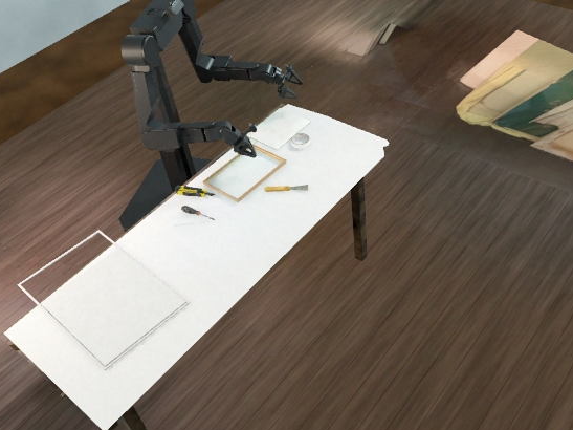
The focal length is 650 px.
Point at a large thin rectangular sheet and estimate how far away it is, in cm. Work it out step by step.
Location: (100, 300)
Endpoints: (66, 332), (136, 260)
Apparent size = √((136 - 66)² + (332 - 260)²) = 100 px
True size ≈ 38.2 cm
Distance = focal length × true size / apparent size = 650 × 38.2 / 100 = 248.3 cm
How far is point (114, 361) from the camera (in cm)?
224.5
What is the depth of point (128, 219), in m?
3.412
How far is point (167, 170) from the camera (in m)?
3.306
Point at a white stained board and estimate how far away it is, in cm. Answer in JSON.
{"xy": [273, 125], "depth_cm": 310.1}
